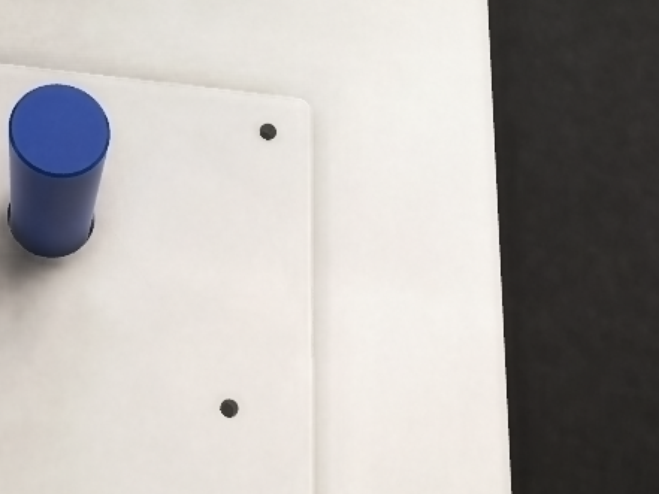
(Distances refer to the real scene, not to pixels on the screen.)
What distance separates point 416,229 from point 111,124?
0.073 m

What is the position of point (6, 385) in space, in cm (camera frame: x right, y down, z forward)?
(-6.2, 2.6, 16.5)

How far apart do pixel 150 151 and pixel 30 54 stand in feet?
0.118

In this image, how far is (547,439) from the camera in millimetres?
216

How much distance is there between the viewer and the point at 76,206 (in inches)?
6.09

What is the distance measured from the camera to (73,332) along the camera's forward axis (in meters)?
0.173

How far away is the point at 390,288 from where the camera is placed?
0.208 metres

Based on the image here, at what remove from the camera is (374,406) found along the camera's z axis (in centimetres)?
19.8

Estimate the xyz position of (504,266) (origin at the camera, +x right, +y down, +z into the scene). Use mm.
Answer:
(41, 5, 226)

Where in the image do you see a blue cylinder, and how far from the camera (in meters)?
[62,136], 0.142 meters

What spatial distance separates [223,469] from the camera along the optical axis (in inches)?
6.86

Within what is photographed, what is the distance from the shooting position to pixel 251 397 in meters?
0.181

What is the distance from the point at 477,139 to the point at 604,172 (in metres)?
0.039

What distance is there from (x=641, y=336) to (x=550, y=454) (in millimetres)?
40

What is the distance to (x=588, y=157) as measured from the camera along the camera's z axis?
24.4cm
